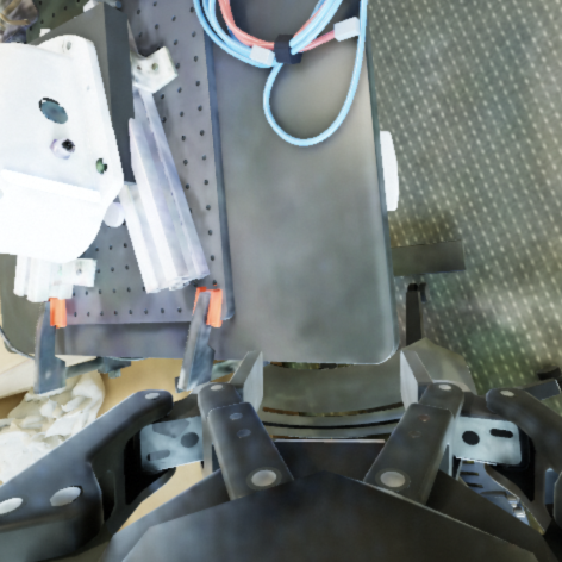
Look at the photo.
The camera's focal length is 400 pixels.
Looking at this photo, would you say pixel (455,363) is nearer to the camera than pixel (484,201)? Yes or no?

yes

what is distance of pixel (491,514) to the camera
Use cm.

7.8 cm

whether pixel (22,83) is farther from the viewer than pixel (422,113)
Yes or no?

no

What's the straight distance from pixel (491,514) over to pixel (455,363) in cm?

51.8 cm

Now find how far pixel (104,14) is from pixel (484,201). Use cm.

80.5 cm

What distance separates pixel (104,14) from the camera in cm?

38.8 cm

